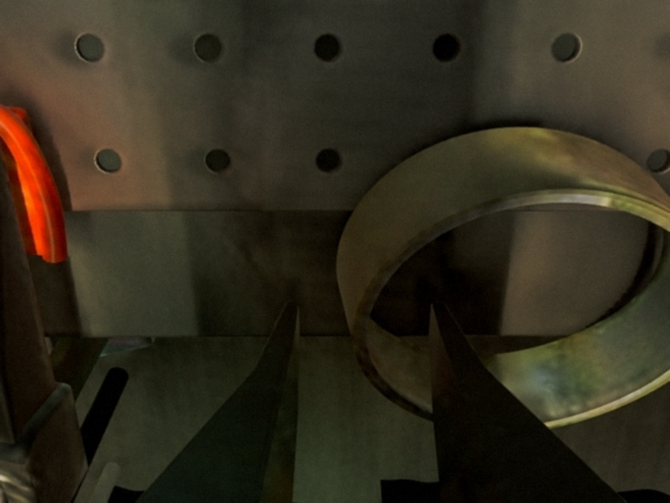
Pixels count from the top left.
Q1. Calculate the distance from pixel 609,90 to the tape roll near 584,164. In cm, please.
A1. ~2.6 centimeters

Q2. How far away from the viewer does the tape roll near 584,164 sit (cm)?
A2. ~13.4 centimeters

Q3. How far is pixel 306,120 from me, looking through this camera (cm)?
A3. ~15.2 centimeters

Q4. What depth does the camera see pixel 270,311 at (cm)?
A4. ~19.0 centimeters

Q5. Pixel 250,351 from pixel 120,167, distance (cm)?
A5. ~108.7 centimeters

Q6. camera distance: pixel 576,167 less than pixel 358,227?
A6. yes

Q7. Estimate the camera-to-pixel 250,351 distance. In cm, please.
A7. ~122.1 centimeters

